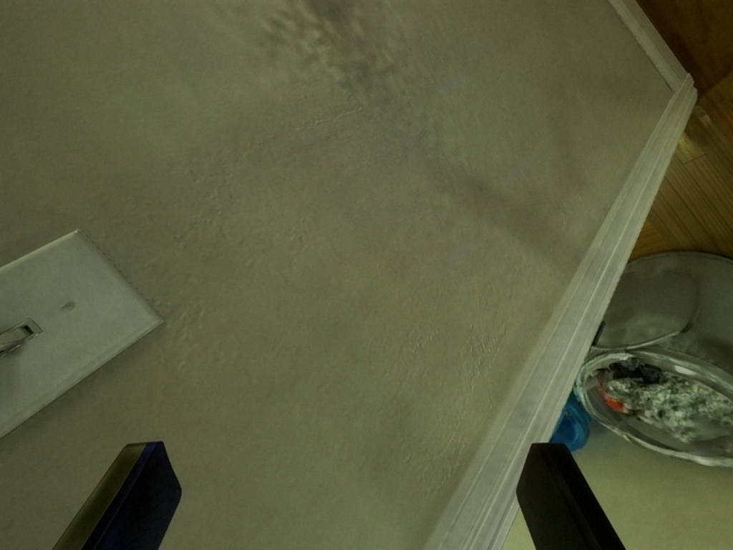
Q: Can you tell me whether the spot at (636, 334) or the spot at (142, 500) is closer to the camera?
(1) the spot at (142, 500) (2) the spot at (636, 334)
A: (1)
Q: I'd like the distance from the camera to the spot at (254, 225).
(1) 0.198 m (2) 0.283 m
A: (2)
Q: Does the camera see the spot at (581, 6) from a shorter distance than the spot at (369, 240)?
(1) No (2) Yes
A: (1)
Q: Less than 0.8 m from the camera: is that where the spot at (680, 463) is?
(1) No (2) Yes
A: (1)
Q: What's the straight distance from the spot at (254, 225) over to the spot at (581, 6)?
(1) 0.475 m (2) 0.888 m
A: (2)
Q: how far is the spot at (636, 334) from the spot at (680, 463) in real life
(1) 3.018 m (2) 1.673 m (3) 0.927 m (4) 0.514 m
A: (4)
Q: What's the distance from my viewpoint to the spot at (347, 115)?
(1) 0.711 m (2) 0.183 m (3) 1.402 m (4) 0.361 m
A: (4)
